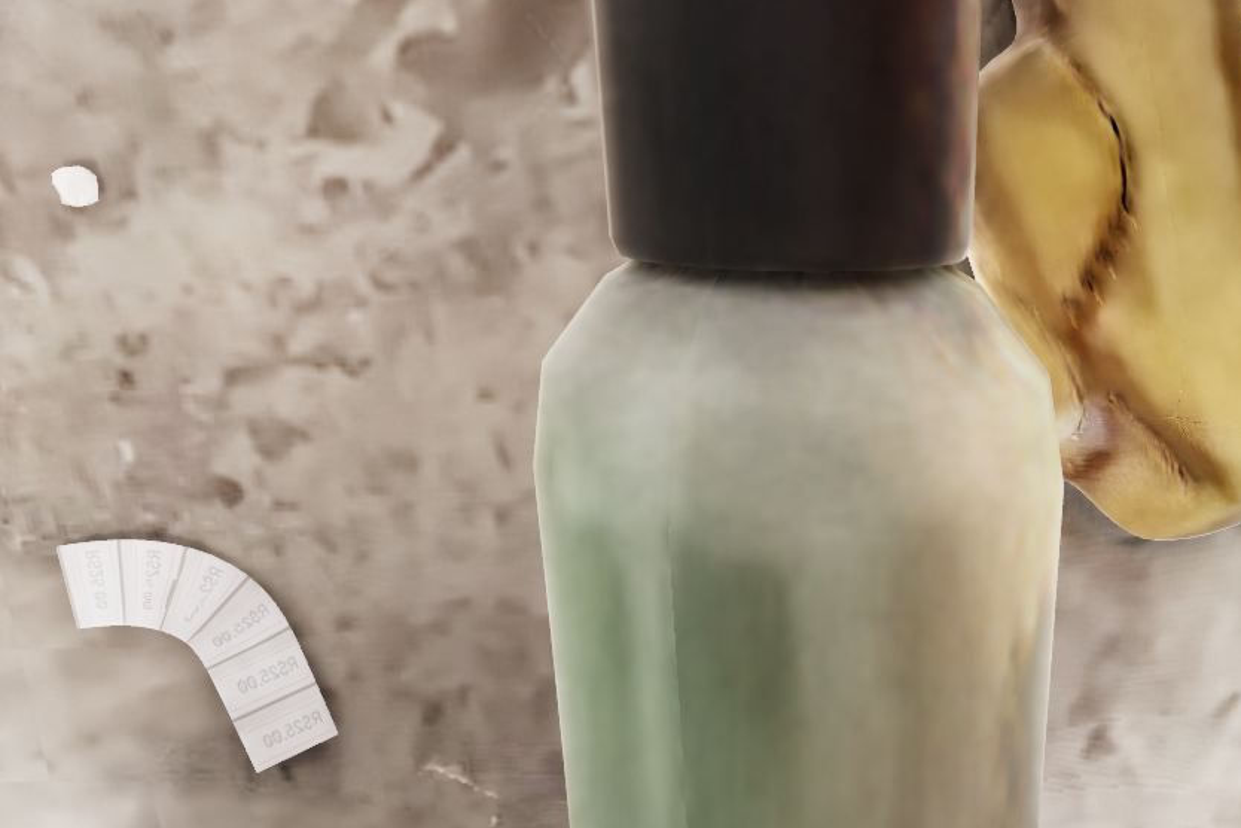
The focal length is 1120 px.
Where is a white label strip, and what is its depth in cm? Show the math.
Position in the image: (229, 632)
Opposite edges: (89, 542), (330, 736)
Size in the image = √((330 - 89)² + (736 - 542)²) = 309 px
Real size ≈ 7.4 cm
Depth = focal length × real size / size in the image = 1120 × 7.4 / 309 = 26.8 cm
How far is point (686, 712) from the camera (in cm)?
7.4
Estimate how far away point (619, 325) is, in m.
0.07
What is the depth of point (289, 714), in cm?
28.4
